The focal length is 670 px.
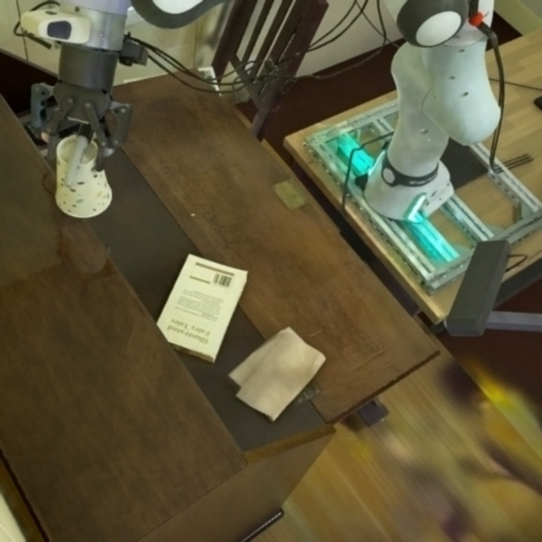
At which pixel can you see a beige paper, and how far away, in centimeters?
(268, 394), 125.4 centimeters

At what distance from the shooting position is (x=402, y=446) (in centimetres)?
212.3

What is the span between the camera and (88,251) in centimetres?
106.9

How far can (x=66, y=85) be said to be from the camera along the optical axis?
0.942 metres

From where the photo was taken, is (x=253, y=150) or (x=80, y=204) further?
(x=253, y=150)

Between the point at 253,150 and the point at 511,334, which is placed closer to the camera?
the point at 253,150

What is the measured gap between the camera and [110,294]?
40.78 inches

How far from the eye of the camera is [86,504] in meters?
0.869

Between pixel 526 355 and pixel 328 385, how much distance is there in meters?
1.339

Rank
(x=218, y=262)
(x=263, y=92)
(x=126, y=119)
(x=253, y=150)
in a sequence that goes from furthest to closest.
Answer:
(x=263, y=92) → (x=253, y=150) → (x=218, y=262) → (x=126, y=119)

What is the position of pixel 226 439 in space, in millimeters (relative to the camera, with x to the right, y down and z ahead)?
(-63, 237, 945)

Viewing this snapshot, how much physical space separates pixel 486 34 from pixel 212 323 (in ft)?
2.305

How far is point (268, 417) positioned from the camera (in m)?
1.239

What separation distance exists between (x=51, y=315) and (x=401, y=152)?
801 millimetres

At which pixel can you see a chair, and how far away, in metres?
[229, 51], 2.071 metres

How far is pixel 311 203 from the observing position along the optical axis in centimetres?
158.4

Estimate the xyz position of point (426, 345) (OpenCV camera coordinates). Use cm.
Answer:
(33.1, 15.8, 142.8)

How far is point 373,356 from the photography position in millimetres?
1372

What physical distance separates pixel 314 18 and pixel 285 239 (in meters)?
0.616

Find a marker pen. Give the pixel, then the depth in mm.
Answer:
(76, 152), 962 mm
